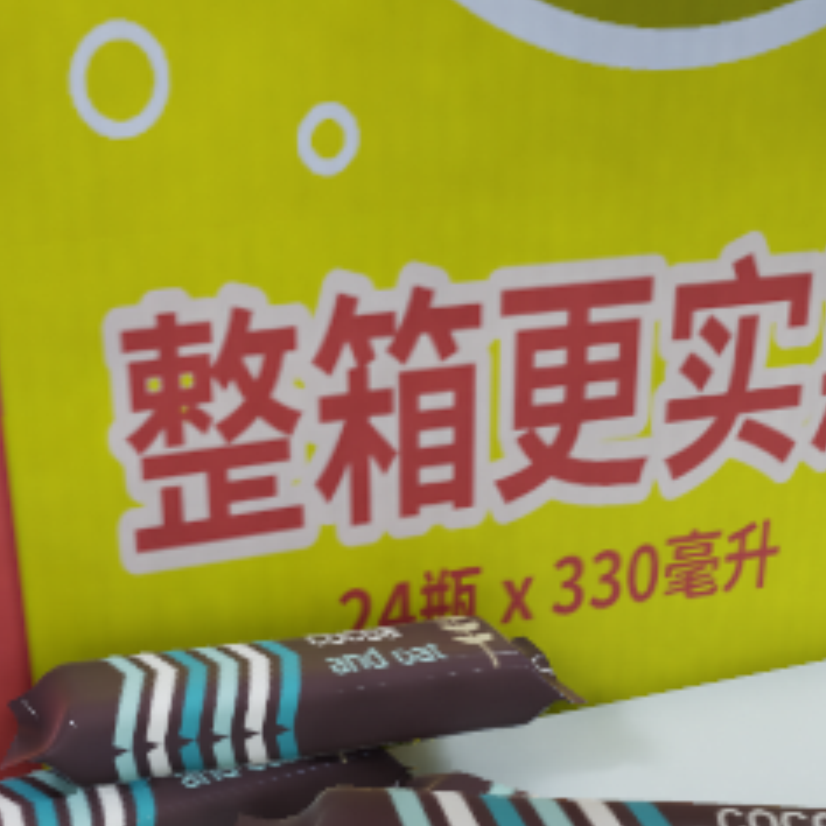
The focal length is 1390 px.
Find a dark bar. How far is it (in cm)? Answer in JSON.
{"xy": [148, 726], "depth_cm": 26.0}
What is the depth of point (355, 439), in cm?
28.5
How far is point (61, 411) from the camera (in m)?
0.264
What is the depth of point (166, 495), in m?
0.277
